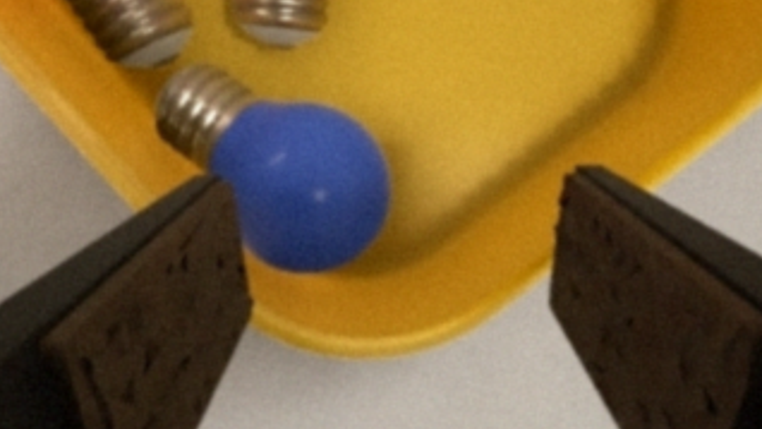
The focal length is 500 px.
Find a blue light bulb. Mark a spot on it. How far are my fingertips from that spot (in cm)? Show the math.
Where the fingertips would meet: at (399, 246), depth: about 8.4 cm
Blue light bulb: at (341, 202), depth: about 11.0 cm
Ahead = object depth - fingertip depth = 11.0 - 8.4 = 2.6 cm
Right of the fingertips: about -1.2 cm
Down from the fingertips: about -0.9 cm
Distance = sqrt(ahead^2 + right^2 + down^2) = sqrt(2.6^2 + (-1.2)^2 + (-0.9)^2) = 3.0 cm
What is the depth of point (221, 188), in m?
0.075
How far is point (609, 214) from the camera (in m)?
0.063
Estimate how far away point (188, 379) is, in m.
0.060
